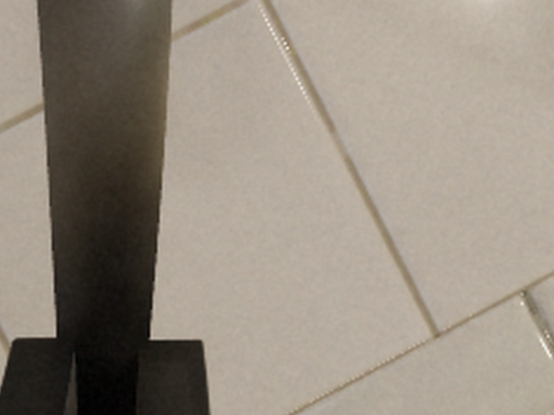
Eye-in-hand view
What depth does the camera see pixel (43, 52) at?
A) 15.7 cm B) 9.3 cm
A)
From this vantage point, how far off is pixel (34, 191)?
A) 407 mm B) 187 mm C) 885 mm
A)
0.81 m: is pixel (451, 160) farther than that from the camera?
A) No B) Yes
A)
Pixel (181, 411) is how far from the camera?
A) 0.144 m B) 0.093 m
A)
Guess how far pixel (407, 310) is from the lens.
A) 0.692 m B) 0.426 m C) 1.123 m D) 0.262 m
B)
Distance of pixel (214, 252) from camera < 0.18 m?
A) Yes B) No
B)
